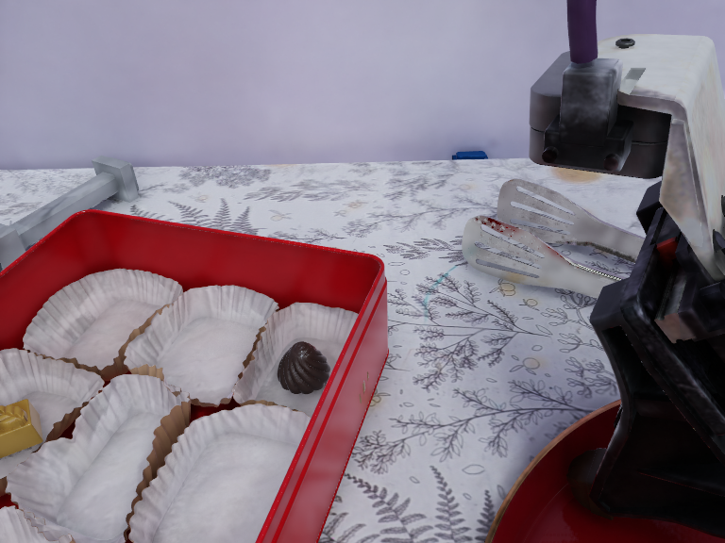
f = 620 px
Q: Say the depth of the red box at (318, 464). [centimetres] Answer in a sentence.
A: The red box at (318, 464) has a depth from the camera of 25.4 centimeters.
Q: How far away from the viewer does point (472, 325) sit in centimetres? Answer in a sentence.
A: Point (472, 325) appears at a camera distance of 38.2 centimeters.
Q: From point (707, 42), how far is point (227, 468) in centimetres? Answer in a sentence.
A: The direct distance between point (707, 42) and point (227, 468) works out to 26.4 centimeters.
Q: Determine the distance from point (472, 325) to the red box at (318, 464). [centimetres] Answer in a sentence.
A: From point (472, 325) to the red box at (318, 464) it is 16.1 centimeters.
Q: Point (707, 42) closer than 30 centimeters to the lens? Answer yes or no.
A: Yes.
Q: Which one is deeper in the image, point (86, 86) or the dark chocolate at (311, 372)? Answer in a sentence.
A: Of the dark chocolate at (311, 372) and point (86, 86), the one farther from the camera is point (86, 86).
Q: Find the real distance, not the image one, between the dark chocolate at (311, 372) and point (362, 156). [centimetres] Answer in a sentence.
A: Taking depth into account, the dark chocolate at (311, 372) and point (362, 156) are 28.6 centimeters apart.
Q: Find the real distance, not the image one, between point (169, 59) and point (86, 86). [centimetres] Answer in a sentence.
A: Measured point to point, point (169, 59) and point (86, 86) are 7.7 centimeters apart.
